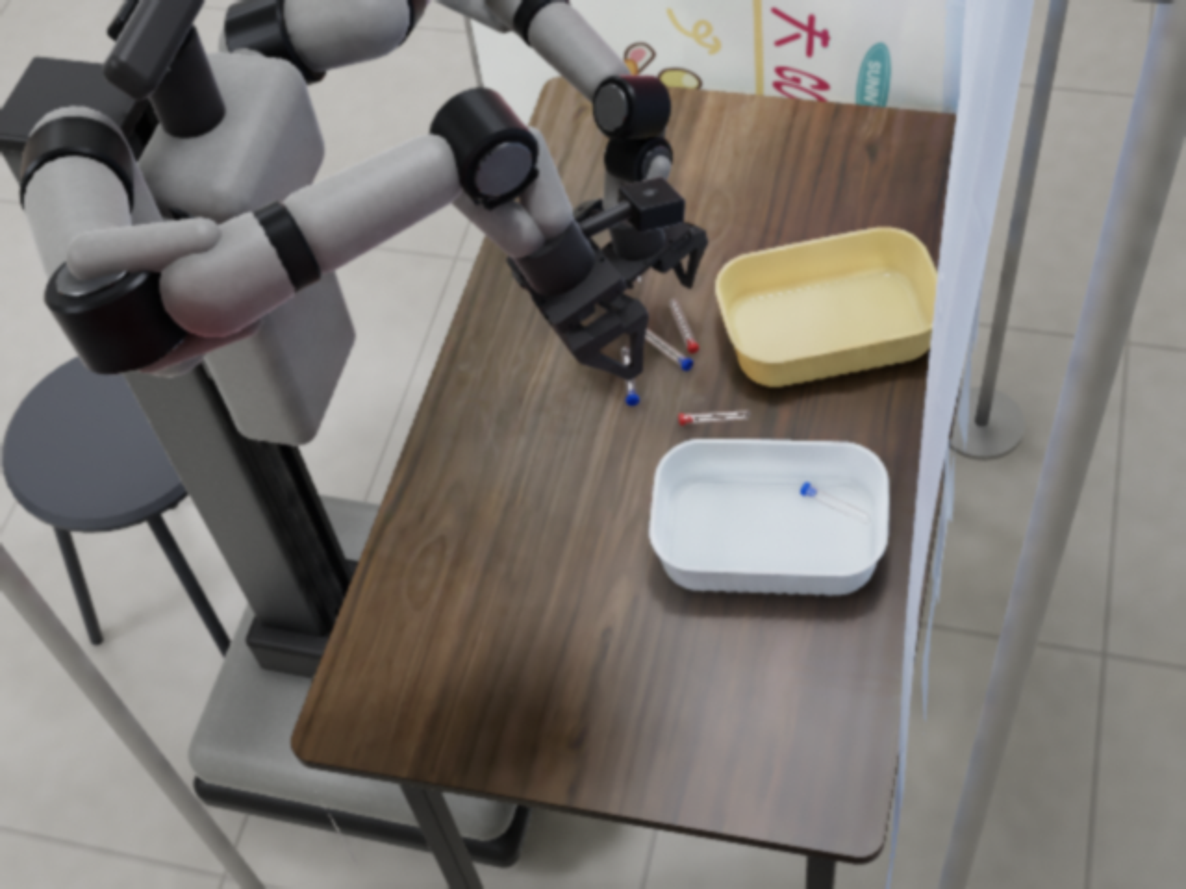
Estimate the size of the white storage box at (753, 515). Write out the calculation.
Physical span ≈ 24.5 cm
Opposite edges: (650, 513), (887, 519)
Span in the image = √((887 - 650)² + (519 - 513)²) = 237 px
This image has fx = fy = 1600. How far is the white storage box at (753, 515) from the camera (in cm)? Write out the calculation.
Distance from the camera = focal length × physical span / span in the image = 1600 × 24.5 / 237 = 165.4 cm
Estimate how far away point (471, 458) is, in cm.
180.5
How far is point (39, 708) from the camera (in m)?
2.515
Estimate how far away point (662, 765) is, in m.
1.575
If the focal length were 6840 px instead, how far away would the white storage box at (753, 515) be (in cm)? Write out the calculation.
Distance from the camera = focal length × physical span / span in the image = 6840 × 24.5 / 237 = 707.1 cm
